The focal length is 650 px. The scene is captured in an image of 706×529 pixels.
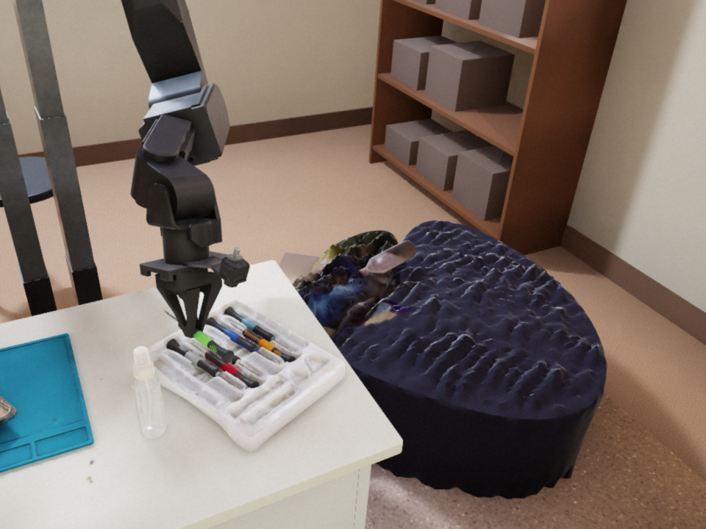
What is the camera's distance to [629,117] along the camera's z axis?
90.10 inches

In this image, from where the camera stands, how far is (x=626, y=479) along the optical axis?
5.608ft

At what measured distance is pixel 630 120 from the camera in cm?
228.5

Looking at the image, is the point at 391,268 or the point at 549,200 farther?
the point at 549,200

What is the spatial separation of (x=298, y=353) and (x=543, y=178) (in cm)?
177.6

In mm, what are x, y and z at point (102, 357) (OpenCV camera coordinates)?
(-357, 133, 911)

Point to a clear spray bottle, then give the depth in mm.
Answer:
[145, 377], 742 mm

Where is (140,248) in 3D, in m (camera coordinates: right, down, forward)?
(-0.837, -0.062, 2.514)

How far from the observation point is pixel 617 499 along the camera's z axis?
165.5cm

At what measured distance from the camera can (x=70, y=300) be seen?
7.256 ft

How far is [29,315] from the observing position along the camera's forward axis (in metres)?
2.13

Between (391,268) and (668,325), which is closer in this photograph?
(391,268)

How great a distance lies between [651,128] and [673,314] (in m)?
0.64

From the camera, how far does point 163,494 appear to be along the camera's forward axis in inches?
28.64

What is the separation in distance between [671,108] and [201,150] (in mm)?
1762

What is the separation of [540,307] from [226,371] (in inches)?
45.08

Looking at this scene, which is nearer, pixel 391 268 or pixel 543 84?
pixel 391 268

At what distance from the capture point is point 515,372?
1.56m
